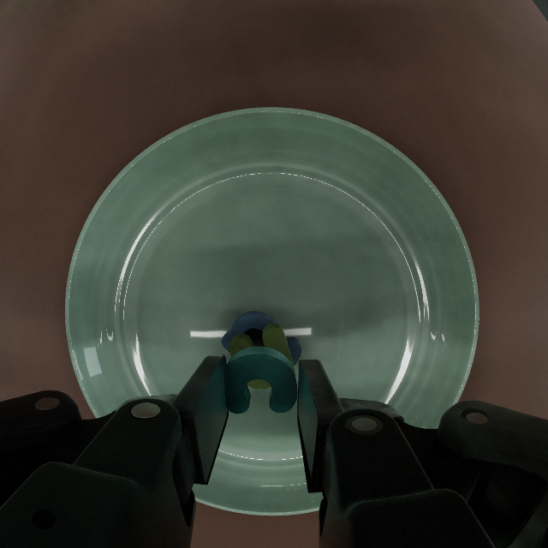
Operator: Could you estimate how far the blue letter at pixel column 251, row 321 is from the camera?
(A) 8in
(B) 5in
Robot: B
